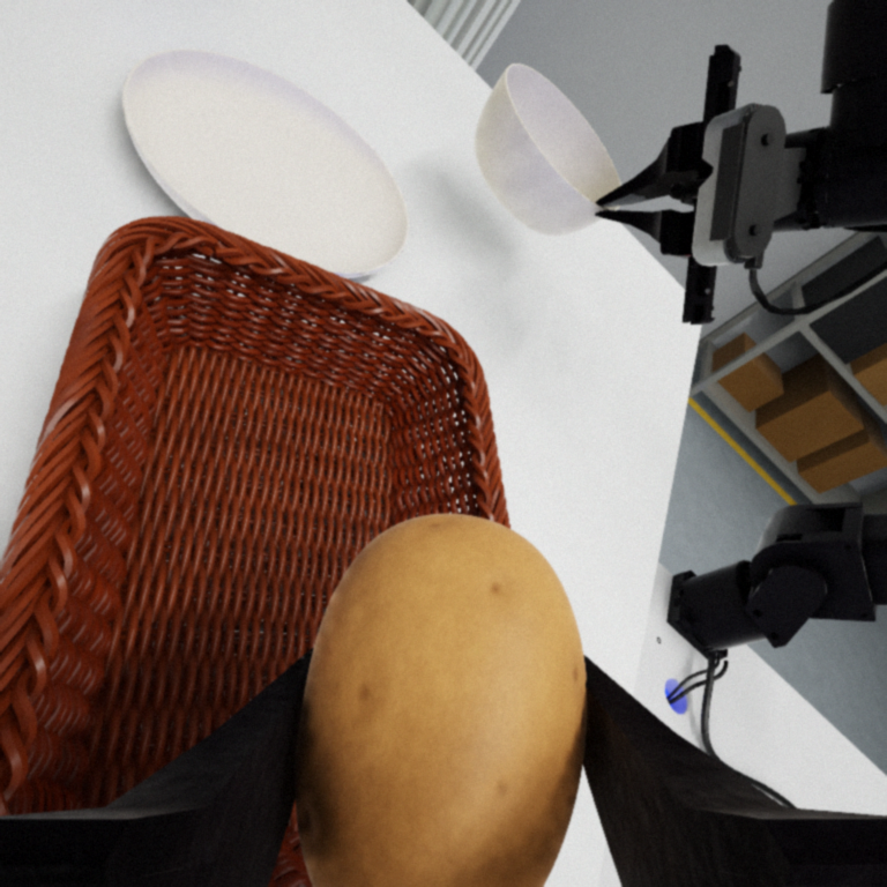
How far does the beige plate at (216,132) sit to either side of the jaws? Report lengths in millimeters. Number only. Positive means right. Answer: -164
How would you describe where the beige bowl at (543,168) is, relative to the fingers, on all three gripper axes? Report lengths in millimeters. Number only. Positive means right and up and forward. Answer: [73, 177, 332]
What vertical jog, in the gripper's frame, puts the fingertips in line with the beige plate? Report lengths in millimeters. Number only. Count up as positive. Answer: 200
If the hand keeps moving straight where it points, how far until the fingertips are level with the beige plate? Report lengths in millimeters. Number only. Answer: 331
